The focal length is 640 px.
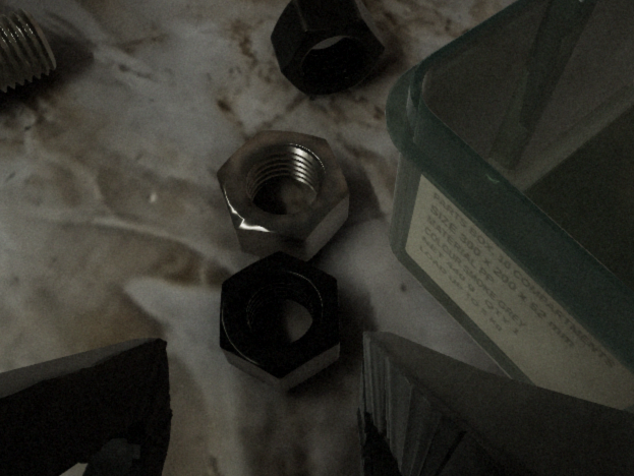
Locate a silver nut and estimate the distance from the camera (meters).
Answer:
[267,153], 0.128 meters

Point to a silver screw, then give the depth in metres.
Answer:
[18, 43], 0.140 metres

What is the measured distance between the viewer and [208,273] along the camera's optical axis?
13.0 centimetres

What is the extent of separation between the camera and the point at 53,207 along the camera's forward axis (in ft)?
0.45

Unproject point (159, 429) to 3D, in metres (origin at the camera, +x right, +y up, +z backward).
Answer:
(-0.022, -0.026, -0.089)

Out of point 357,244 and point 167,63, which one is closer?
point 357,244

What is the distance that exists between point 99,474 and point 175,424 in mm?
37

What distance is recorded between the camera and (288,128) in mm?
145

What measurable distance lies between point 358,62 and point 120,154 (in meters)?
0.06

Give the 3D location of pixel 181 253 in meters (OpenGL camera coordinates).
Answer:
(-0.028, -0.003, -0.132)

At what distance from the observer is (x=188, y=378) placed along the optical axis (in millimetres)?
120

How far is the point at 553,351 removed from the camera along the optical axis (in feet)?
0.30

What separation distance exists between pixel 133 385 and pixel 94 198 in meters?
0.07

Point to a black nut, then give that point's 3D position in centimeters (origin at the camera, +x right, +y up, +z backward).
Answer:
(325, 349), at (0.1, -1.9, -11.0)

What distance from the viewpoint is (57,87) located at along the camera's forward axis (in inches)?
5.96

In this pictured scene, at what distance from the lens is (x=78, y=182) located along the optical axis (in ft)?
0.46

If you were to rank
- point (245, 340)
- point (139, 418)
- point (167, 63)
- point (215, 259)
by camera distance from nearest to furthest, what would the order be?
point (139, 418)
point (245, 340)
point (215, 259)
point (167, 63)

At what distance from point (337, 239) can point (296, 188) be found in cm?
1.5

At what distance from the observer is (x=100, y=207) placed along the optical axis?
0.14 metres

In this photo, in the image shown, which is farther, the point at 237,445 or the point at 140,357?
the point at 237,445
